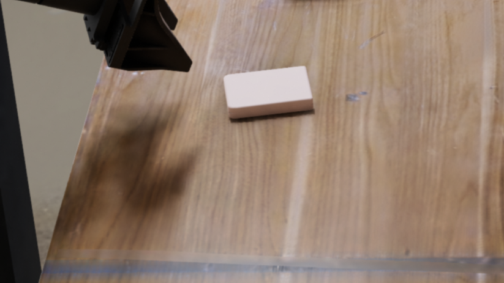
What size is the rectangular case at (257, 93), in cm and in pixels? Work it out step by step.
Real size ≈ 8.4 cm
Opposite edges: (226, 97), (310, 87)
Apparent size = sqrt((310 - 226)^2 + (97 - 87)^2) = 85 px
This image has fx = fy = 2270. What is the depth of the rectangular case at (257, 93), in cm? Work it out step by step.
Distance = focal length * real size / apparent size = 2270 * 8.4 / 85 = 224.3 cm
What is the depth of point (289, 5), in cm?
240.1
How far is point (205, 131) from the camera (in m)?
2.207
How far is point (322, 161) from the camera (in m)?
2.156
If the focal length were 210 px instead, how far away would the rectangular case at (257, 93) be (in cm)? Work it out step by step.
Distance = focal length * real size / apparent size = 210 * 8.4 / 85 = 20.8 cm
